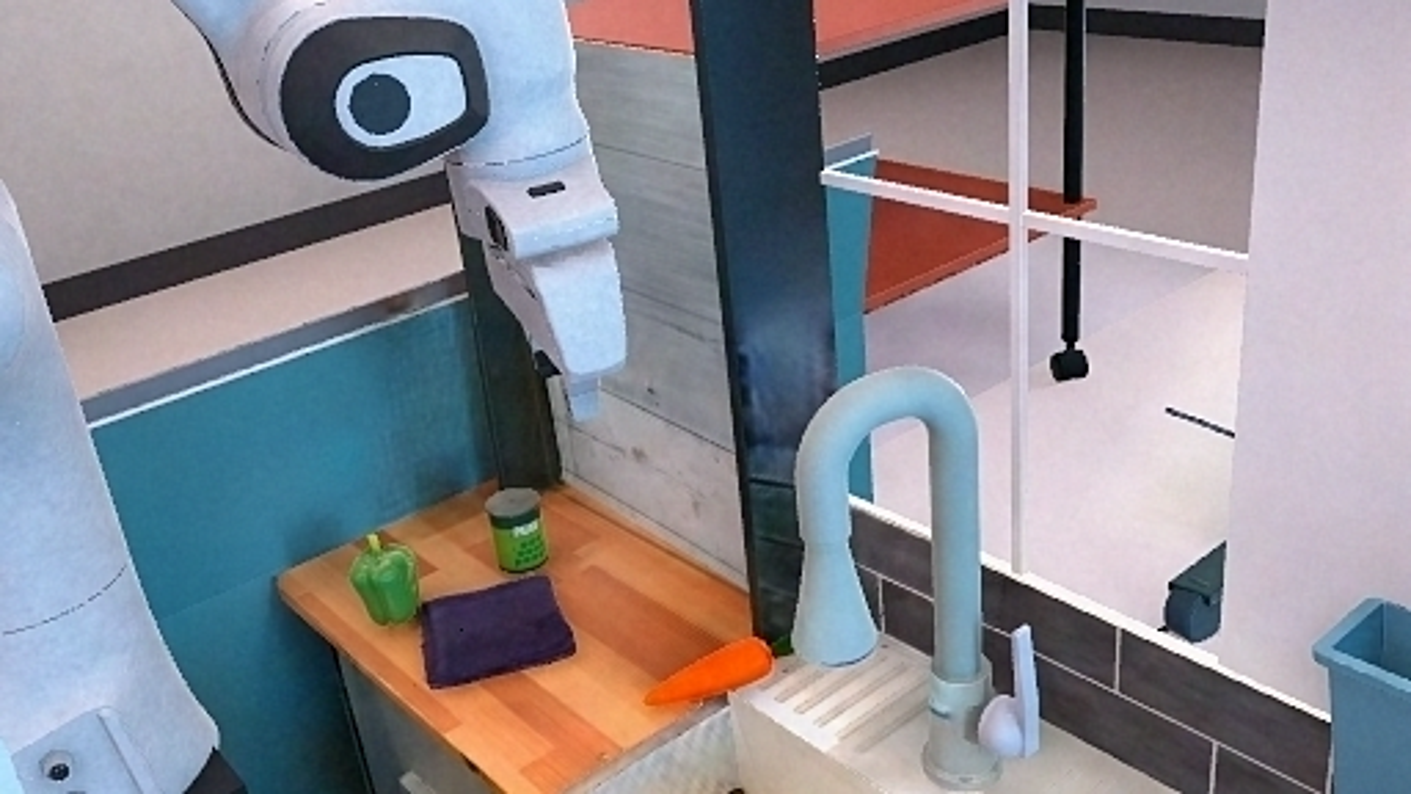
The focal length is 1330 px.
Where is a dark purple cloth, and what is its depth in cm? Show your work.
Position in the image: (522, 624)
Endpoints: (422, 647), (564, 615)
Size in pixels = √((564 - 422)² + (647 - 615)²) = 146 px
Actual size ≈ 10.5 cm
Distance = focal length × actual size / size in pixels = 1330 × 10.5 / 146 = 95.7 cm
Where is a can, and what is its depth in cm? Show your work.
Position in the image: (508, 508)
Endpoints: (510, 488), (523, 572)
Size in pixels = √((523 - 510)² + (572 - 488)²) = 85 px
Actual size ≈ 6.8 cm
Distance = focal length × actual size / size in pixels = 1330 × 6.8 / 85 = 106.4 cm
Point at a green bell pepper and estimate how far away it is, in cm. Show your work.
Position in the image: (395, 602)
Endpoints: (384, 545), (384, 625)
Size in pixels = 625 - 545 = 80 px
Actual size ≈ 6.0 cm
Distance = focal length × actual size / size in pixels = 1330 × 6.0 / 80 = 99.8 cm
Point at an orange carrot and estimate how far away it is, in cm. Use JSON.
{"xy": [742, 663], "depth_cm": 88.5}
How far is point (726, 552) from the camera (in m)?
1.01
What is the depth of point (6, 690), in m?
0.71
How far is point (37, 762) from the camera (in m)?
0.72
